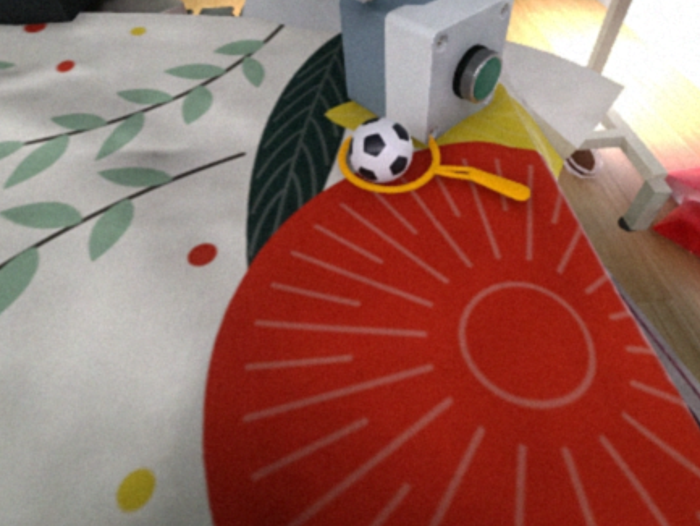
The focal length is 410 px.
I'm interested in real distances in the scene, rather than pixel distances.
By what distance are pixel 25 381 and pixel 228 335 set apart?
0.079 m

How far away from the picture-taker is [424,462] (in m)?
0.141

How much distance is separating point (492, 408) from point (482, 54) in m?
0.172

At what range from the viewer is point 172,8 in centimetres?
35.5

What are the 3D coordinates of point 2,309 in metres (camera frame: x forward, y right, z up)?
(0.194, -0.153, -0.019)

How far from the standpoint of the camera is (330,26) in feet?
1.094

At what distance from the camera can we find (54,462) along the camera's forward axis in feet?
0.506

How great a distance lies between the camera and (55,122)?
27.4 cm

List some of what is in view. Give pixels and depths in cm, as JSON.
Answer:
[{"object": "toy football", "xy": [390, 157], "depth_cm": 20.0}, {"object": "push button box", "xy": [440, 60], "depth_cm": 19.6}]

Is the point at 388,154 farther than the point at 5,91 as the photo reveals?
No

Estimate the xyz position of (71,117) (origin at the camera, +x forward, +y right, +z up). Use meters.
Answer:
(0.276, -0.183, 0.099)

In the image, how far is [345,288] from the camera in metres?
0.184

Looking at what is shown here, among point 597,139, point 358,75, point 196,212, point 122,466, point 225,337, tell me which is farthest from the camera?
point 597,139

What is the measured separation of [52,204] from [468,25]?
0.797 feet

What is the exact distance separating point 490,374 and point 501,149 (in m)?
0.138

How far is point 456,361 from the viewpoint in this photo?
159mm

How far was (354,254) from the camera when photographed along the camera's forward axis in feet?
0.639

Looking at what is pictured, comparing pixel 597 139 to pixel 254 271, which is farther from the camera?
pixel 597 139
